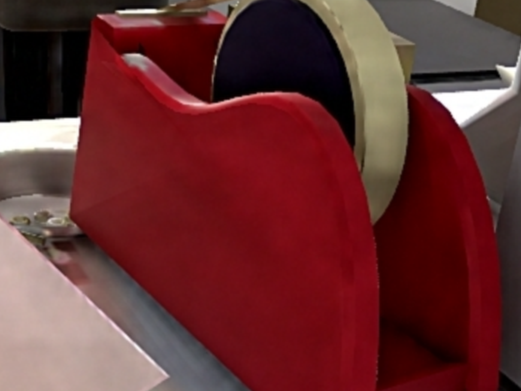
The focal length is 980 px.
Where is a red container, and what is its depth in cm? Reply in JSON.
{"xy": [333, 232], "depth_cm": 28.7}
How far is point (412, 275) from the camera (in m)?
0.339
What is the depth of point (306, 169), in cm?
29.3
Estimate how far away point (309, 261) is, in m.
0.298
